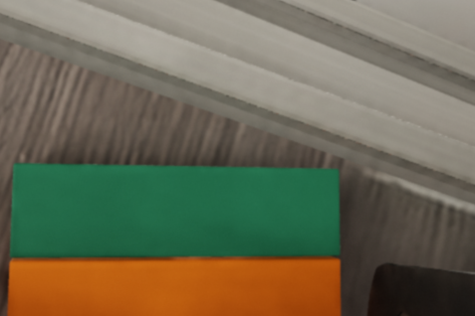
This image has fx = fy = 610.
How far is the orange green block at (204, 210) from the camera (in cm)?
11.9
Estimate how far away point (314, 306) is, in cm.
12.0
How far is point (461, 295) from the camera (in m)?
0.090
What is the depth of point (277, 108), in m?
0.170
